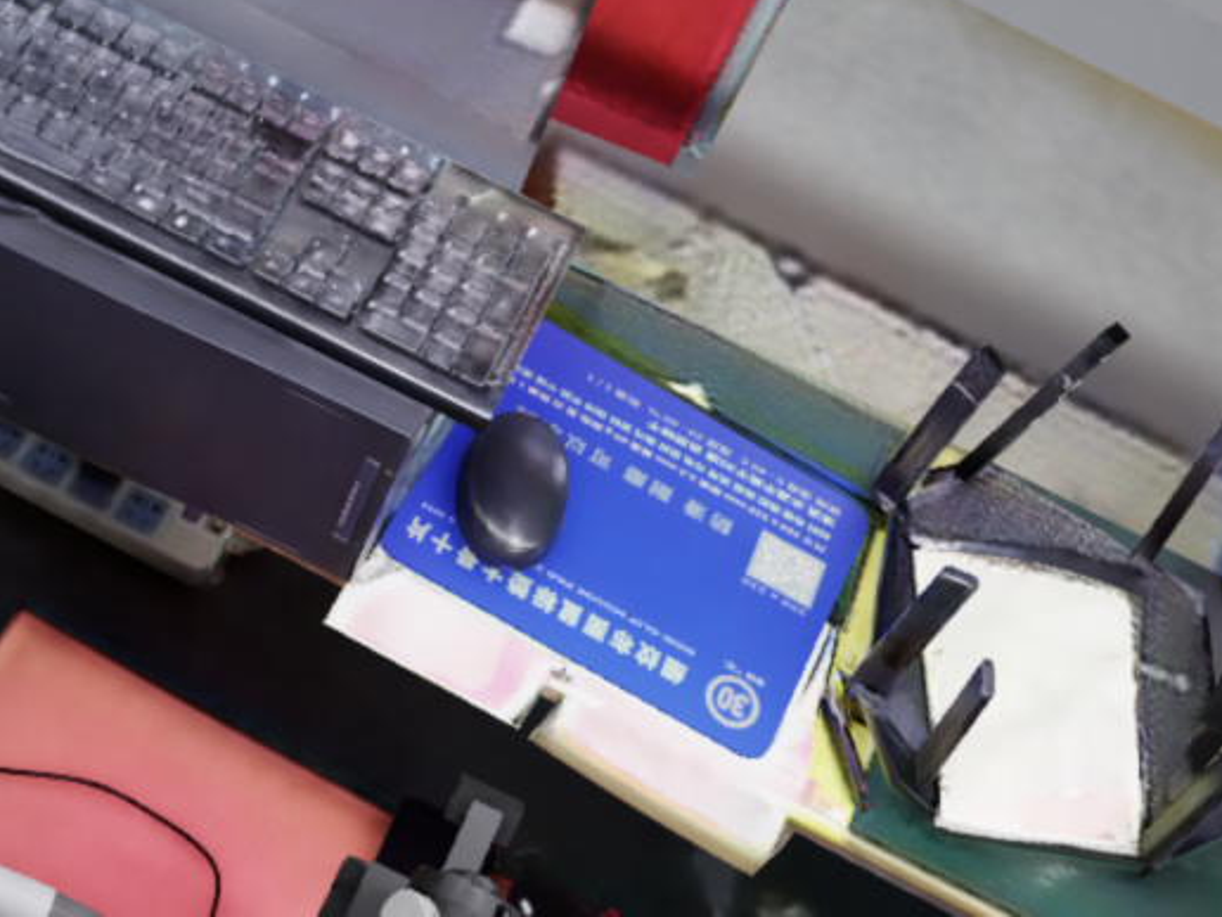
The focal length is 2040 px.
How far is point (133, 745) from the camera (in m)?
1.473
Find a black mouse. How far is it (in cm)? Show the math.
Location: (515, 489)
Opposite edges: (457, 482), (567, 500)
Size in the image = sqrt((567 - 457)^2 + (500 - 482)^2) = 111 px
Physical size: about 6.7 cm
Distance = focal length * physical size / size in the image = 2040 * 6.7 / 111 = 123.1 cm
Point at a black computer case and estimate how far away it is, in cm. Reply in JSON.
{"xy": [252, 432], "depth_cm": 110.4}
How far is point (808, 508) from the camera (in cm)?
129.0
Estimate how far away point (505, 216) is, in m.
1.130
